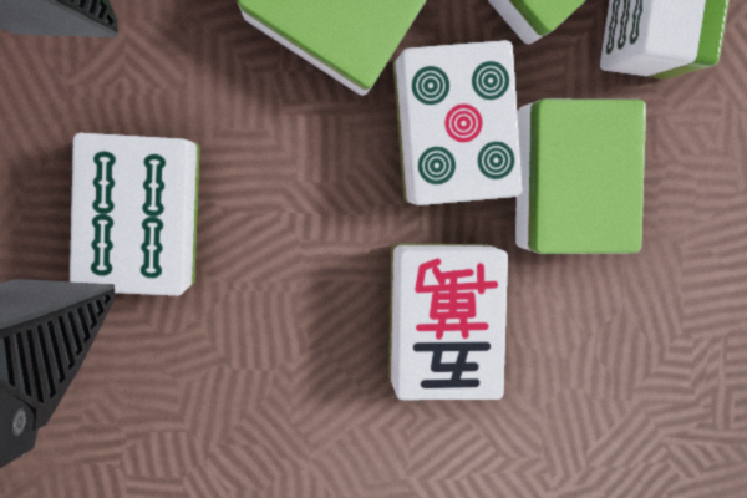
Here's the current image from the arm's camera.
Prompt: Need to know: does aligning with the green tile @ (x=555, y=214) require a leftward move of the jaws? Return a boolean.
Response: false

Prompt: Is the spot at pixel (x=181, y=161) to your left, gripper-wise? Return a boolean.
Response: false

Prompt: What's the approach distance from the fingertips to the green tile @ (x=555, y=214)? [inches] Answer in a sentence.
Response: Depth-wise, along the approach, the green tile @ (x=555, y=214) lies in front of the fingers by 2.0 inches.

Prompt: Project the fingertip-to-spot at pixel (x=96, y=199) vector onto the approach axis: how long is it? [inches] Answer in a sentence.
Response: Along the tool axis, the spot at pixel (x=96, y=199) sits beyond the tool tip by 1.2 inches.

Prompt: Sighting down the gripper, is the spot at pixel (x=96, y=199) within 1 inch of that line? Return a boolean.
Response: true

